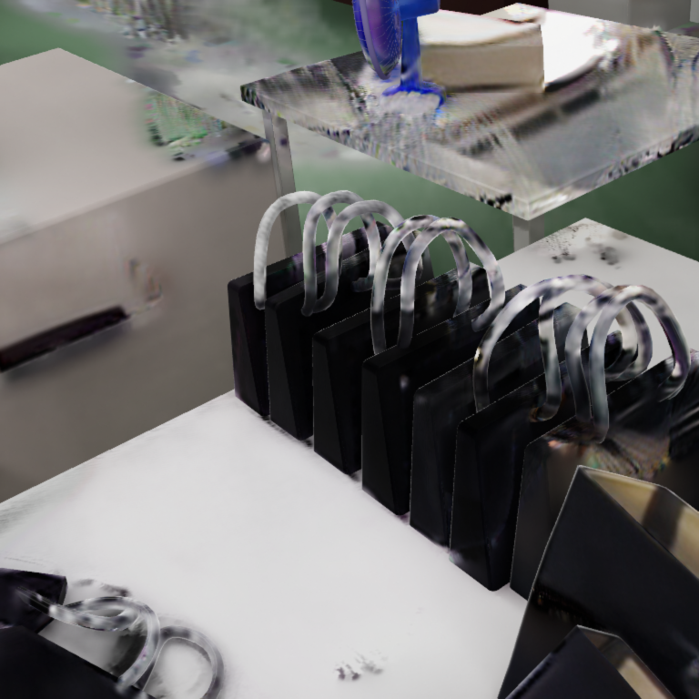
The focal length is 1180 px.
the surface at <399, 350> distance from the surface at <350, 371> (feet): 0.3
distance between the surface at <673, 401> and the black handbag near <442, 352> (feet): 0.8
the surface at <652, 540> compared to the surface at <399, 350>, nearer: surface at <652, 540>
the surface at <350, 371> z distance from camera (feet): 4.2
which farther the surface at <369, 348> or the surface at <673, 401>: surface at <369, 348>
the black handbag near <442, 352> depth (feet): 4.0
